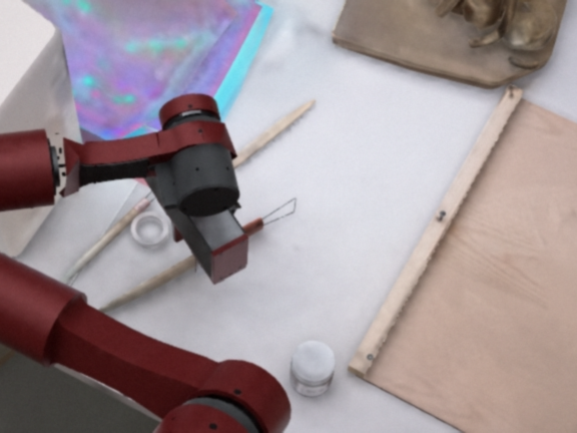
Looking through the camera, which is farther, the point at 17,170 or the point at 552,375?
the point at 552,375

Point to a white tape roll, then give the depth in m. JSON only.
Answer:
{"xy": [143, 215], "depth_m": 1.465}

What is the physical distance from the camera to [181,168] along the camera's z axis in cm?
110.7

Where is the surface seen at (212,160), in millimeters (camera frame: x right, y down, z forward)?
(-69, -51, 1106)

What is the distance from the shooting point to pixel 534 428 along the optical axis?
1377mm

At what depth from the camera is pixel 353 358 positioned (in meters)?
1.39

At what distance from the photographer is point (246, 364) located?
3.389 feet

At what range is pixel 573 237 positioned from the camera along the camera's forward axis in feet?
4.90

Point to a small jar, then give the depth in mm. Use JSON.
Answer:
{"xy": [317, 392], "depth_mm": 1369}

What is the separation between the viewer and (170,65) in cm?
155.6

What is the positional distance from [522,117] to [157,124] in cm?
46.8

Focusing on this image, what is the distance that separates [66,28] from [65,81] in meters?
0.26

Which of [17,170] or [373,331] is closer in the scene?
[17,170]

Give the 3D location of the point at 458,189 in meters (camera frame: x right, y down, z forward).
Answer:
(0.209, -0.033, 1.498)

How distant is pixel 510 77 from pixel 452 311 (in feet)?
1.10

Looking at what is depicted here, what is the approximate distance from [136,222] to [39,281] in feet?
1.32

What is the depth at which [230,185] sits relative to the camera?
1.10m

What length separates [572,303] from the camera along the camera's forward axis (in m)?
1.45

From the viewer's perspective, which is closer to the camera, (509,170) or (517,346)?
(517,346)
